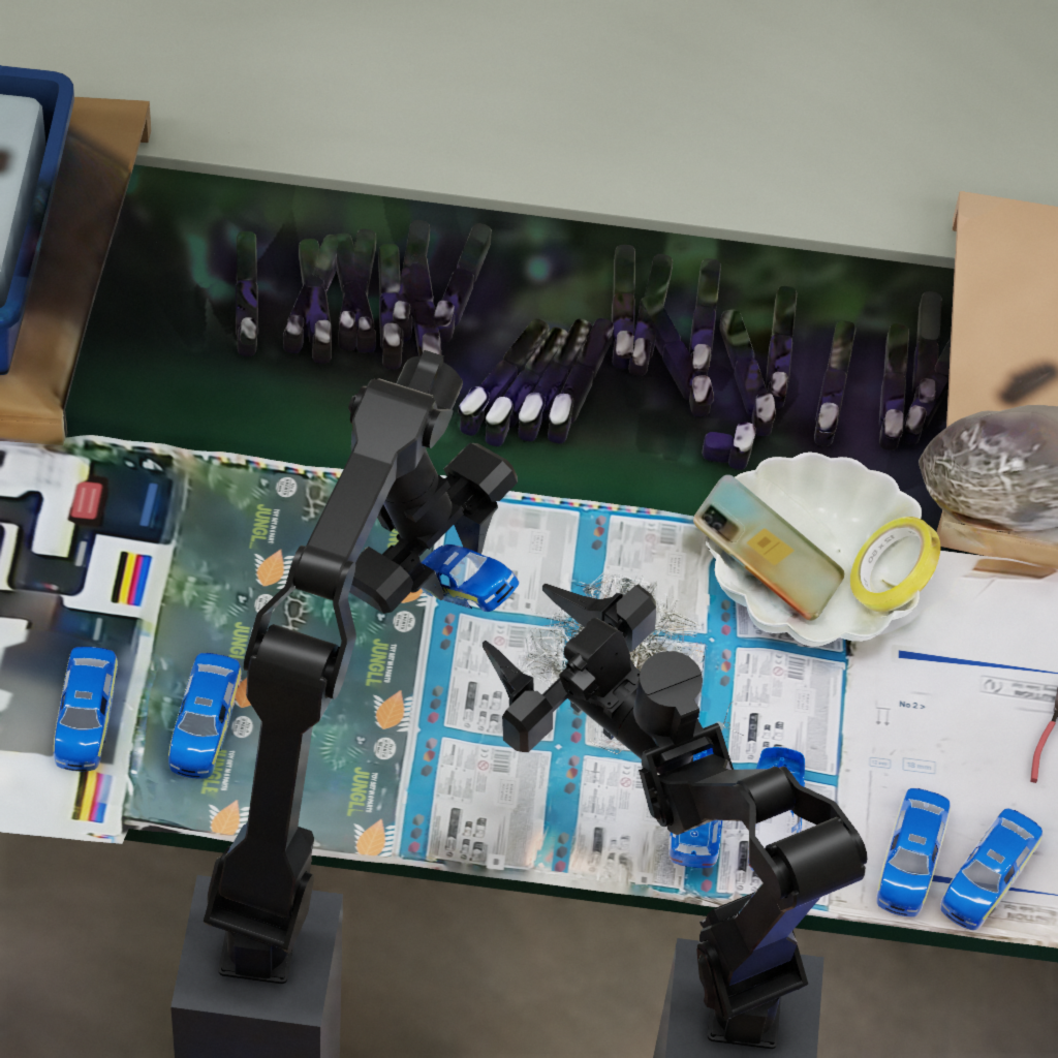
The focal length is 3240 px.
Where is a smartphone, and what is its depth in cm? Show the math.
Position in the image: (803, 560)
Edges: (708, 496), (830, 599)
Size in pixels = √((830 − 708)² + (599 − 496)²) = 160 px
Real size ≈ 16.3 cm
Distance = focal length × real size / size in pixels = 3240 × 16.3 / 160 = 330.1 cm
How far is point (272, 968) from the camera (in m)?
3.02
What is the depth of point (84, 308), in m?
3.40
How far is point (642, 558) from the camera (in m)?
3.32
